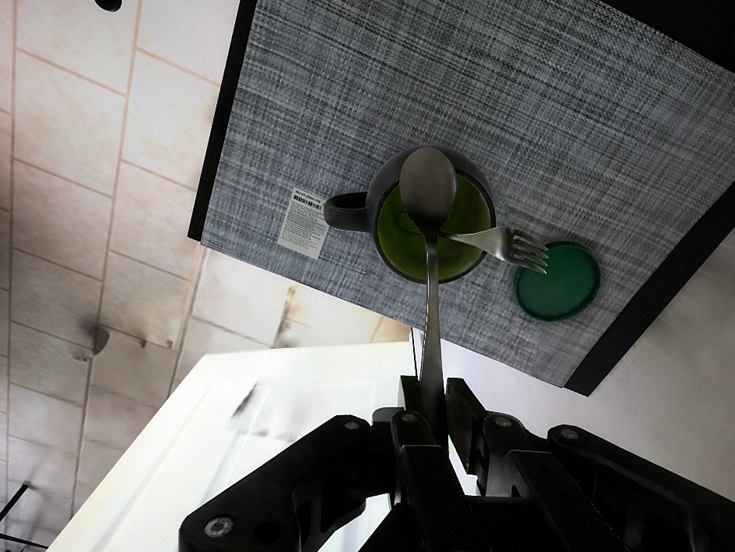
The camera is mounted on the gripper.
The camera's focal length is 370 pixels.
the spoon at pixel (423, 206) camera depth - 21.9 cm
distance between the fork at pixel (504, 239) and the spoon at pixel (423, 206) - 7.4 cm
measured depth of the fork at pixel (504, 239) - 25.7 cm
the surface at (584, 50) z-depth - 31.4 cm
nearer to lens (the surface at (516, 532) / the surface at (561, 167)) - the surface at (516, 532)
